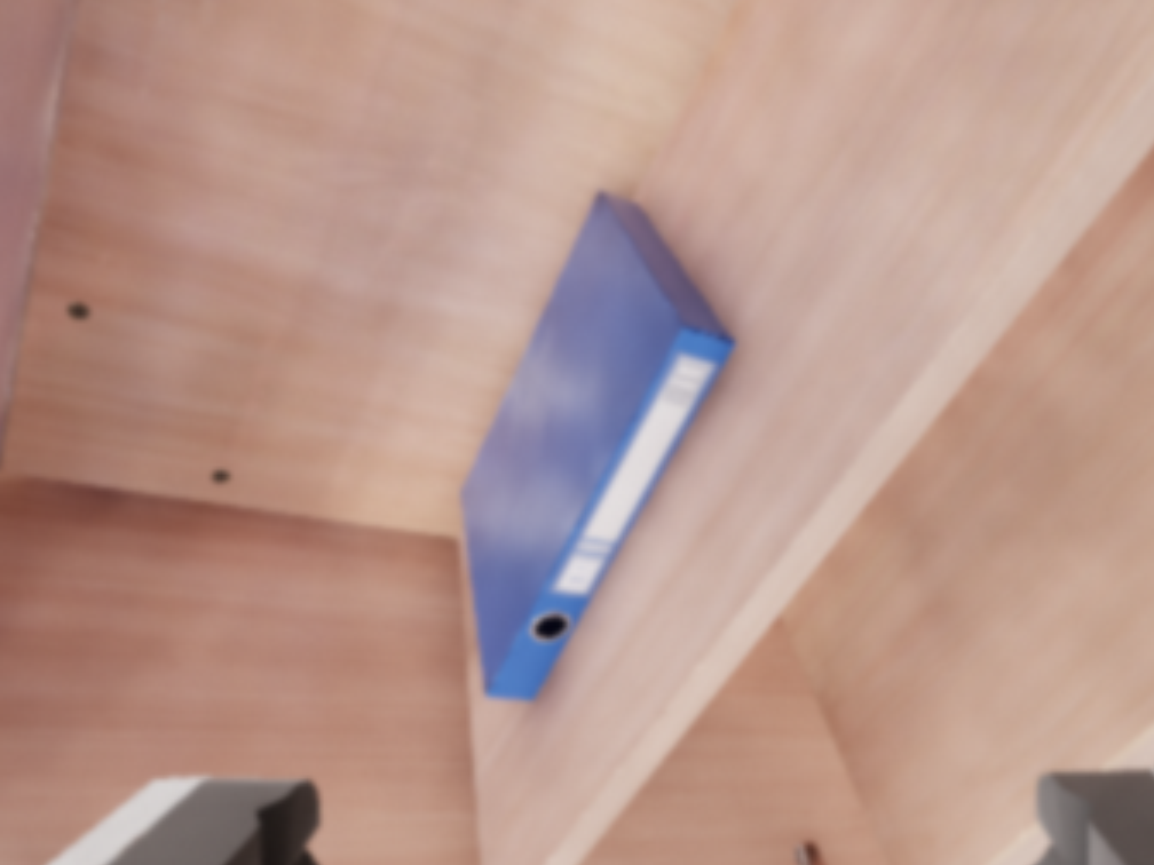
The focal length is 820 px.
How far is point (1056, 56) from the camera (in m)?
0.34
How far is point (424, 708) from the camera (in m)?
0.69
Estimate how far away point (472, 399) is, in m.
0.76
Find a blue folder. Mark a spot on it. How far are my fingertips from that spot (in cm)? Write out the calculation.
Where the fingertips would meet: at (675, 836), depth ≈ 8.3 cm
Blue folder: at (544, 489), depth ≈ 58.7 cm
Forward = object depth − fingertip depth = 58.7 − 8.3 = 50.4 cm
Right of the fingertips ≈ -9.9 cm
Down from the fingertips ≈ 5.4 cm
Total distance = √(forward² + right² + down²) = √(50.4² + (-9.9)² + 5.4²) = 51.6 cm
